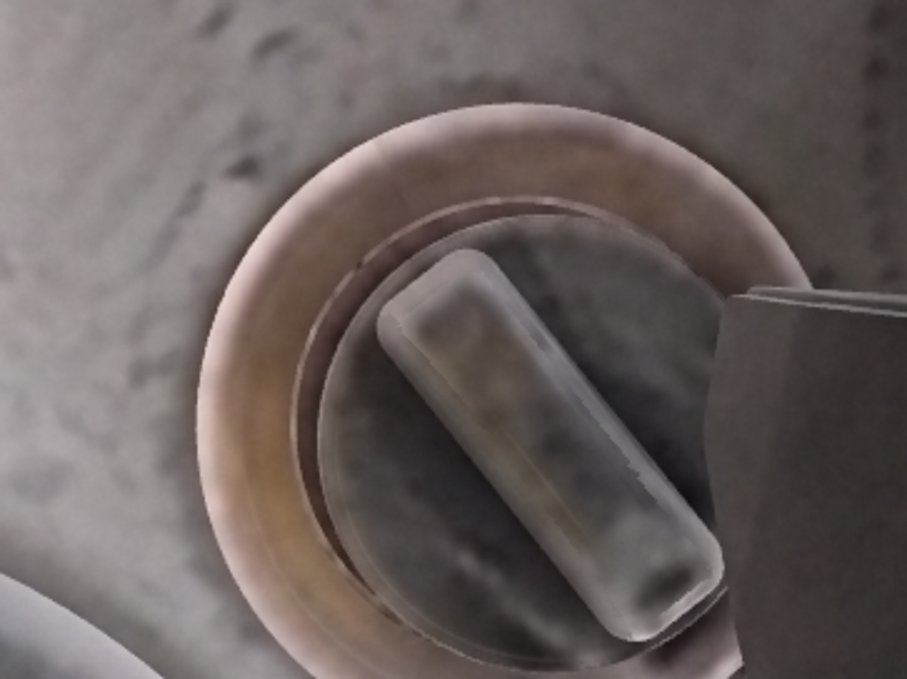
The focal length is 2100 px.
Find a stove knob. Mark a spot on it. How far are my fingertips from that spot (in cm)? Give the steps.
Where the fingertips would meet: at (286, 358), depth ≈ 11.9 cm
Stove knob: at (533, 460), depth ≈ 15.6 cm
Ahead = object depth - fingertip depth = 15.6 - 11.9 = 3.7 cm
Right of the fingertips ≈ 1.7 cm
Down from the fingertips ≈ 0.9 cm
Total distance = √(ahead² + right² + down²) = √(3.7² + 1.7² + 0.9²) = 4.2 cm
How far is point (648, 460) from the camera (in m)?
0.163
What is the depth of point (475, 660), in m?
0.166
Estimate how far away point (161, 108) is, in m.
0.180
